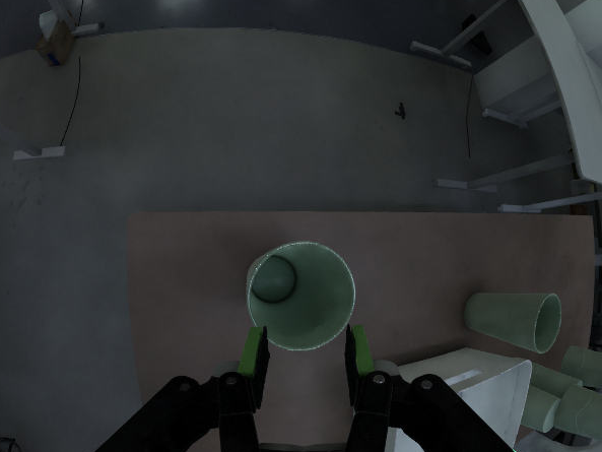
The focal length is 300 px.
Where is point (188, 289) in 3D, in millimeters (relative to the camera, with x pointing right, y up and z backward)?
(-142, -81, -355)

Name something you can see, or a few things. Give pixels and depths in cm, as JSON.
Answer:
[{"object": "green cup", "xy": [283, 294], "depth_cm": 38.0}, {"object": "carton", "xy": [61, 45], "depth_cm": 99.7}]

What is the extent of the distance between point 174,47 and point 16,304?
152.6 centimetres

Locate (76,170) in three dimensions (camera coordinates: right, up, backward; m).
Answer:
(-1.034, 0.255, -1.094)

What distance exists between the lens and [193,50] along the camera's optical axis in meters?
1.28

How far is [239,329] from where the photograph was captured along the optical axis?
1.201ft

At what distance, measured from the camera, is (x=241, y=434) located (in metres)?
0.08

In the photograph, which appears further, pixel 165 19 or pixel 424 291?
pixel 165 19

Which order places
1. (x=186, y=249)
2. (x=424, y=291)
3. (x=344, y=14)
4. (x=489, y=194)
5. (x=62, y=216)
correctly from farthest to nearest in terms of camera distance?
(x=489, y=194), (x=344, y=14), (x=62, y=216), (x=424, y=291), (x=186, y=249)

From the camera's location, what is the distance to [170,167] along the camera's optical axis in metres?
1.21

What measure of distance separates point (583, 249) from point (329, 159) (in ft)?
3.69

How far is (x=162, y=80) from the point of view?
1228mm

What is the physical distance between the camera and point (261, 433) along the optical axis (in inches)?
14.09

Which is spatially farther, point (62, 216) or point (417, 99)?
point (417, 99)

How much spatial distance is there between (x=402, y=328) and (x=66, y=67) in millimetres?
1854

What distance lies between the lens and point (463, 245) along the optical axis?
46.6 centimetres

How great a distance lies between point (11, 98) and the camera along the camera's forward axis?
99.0 cm

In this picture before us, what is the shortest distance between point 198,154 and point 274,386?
1.11m
